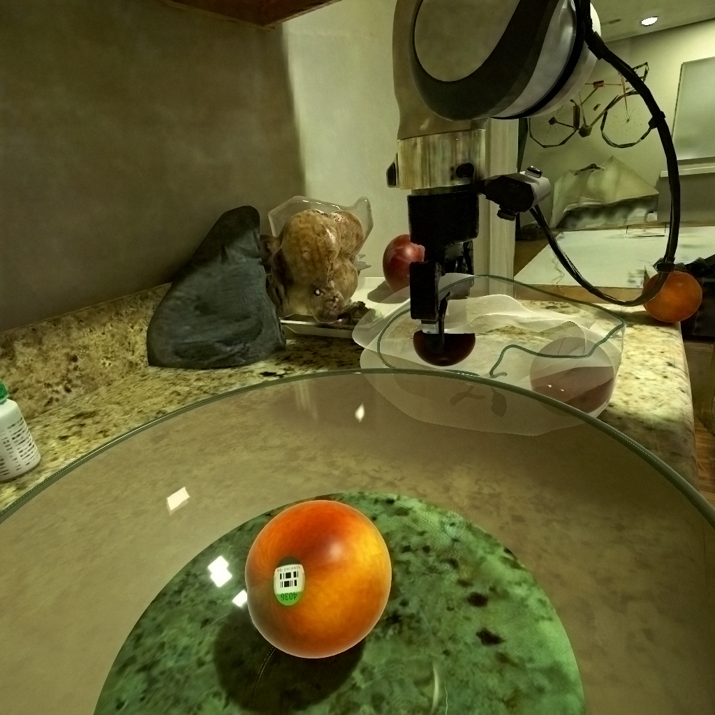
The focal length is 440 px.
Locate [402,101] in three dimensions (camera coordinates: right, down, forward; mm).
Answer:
(43, -244, 422)

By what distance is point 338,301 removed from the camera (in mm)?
665

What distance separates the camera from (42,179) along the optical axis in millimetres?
520

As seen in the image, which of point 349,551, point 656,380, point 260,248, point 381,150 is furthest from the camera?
point 381,150

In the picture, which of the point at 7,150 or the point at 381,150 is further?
the point at 381,150

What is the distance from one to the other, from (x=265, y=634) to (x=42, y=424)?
445 millimetres

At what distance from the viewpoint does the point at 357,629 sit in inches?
7.56

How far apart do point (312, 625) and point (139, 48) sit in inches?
28.49

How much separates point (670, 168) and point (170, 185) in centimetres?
61.8

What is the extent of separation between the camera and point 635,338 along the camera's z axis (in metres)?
0.544

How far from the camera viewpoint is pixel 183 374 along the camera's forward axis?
59.7 centimetres

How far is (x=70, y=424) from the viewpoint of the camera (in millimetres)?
496

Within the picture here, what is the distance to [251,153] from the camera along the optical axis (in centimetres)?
78.0

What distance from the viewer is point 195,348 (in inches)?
24.24

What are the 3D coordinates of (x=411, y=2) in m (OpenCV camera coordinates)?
(0.047, -0.306, 0.381)

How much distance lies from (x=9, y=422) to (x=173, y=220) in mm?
382

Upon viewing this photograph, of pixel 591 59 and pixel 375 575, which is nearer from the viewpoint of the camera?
pixel 375 575
